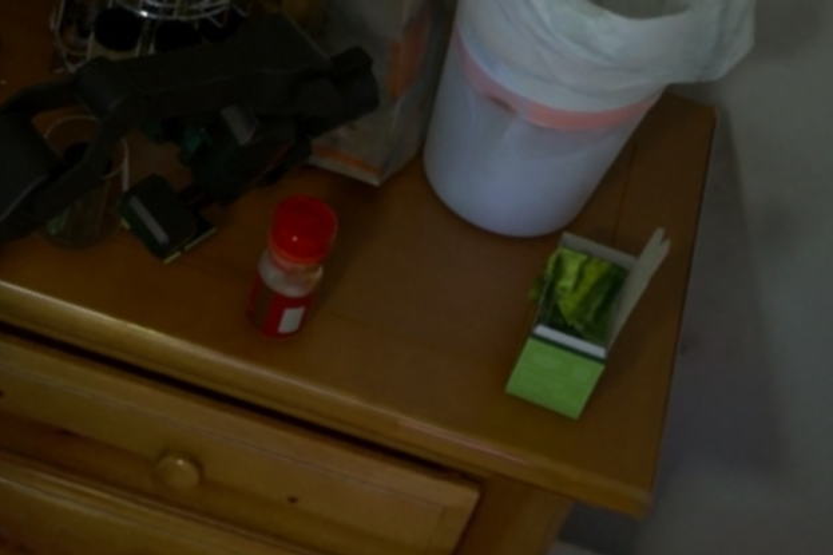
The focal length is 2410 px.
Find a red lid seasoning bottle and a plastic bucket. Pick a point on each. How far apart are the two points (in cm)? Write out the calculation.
Red lid seasoning bottle: at (270, 293), depth ≈ 203.3 cm
Plastic bucket: at (494, 163), depth ≈ 213.6 cm
Difference across the image ≈ 22.9 cm
Depth difference = 213.6 - 203.3 = 10.3 cm
Distance = √(difference across the image² + depth difference²) = √(22.9² + 10.3²) = 25.1 cm
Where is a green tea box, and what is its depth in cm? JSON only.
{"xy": [582, 288], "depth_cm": 208.1}
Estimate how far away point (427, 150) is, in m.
2.228
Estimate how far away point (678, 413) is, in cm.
279.6
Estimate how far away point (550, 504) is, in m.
2.182
